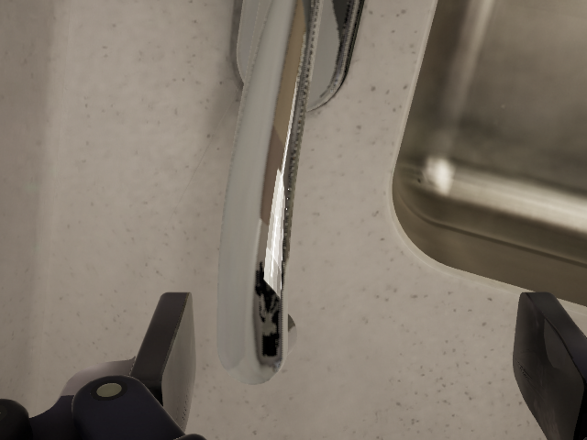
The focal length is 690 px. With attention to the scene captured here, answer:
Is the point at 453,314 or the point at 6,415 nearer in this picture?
the point at 6,415

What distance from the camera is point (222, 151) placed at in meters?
0.385

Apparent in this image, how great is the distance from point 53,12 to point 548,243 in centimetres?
34.3

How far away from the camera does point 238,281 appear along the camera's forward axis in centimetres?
23.9

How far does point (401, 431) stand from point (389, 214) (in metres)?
0.130

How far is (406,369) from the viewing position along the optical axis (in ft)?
1.279

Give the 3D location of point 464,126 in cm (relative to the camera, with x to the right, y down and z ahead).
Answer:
(12.0, -6.6, 48.8)

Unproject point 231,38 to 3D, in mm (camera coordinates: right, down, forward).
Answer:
(-33, -95, 366)

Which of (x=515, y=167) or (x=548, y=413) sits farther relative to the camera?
(x=515, y=167)

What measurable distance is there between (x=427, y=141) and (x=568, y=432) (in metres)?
0.378

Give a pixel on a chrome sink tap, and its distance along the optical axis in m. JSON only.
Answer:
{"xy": [256, 302], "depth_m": 0.238}

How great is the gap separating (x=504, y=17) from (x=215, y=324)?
0.276 metres

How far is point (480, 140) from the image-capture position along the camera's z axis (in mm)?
488

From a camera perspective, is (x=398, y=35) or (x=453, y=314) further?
(x=453, y=314)

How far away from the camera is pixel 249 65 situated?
0.261 meters

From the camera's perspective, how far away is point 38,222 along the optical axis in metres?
0.427

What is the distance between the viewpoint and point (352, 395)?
404 millimetres

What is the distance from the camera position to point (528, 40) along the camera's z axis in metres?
0.462
